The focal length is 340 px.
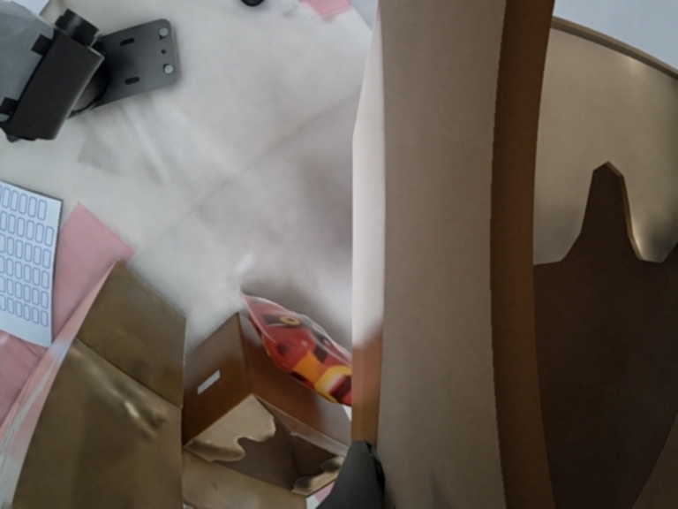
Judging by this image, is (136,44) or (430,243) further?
(136,44)

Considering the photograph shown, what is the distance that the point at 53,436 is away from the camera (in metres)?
0.120

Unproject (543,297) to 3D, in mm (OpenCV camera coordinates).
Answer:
(114, 24, 164)

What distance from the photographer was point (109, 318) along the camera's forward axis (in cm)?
24.0

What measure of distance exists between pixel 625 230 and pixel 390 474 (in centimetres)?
12.8

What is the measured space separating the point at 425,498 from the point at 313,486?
43.3 cm

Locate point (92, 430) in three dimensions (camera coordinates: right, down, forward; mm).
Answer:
(-151, 108, 150)

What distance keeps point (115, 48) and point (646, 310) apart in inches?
16.25

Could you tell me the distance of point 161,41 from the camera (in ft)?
0.796

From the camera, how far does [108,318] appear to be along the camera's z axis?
0.238 m

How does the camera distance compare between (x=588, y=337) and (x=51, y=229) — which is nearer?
(x=588, y=337)

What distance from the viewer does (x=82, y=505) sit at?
0.105 m

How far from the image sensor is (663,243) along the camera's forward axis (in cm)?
6.1

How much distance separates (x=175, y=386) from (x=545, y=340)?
0.929 ft

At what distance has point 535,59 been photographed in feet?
0.042

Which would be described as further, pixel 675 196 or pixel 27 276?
pixel 27 276

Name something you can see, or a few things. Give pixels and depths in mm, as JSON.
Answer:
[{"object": "red snack packet", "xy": [326, 359], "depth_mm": 331}]

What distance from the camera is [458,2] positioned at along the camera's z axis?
0.017 m
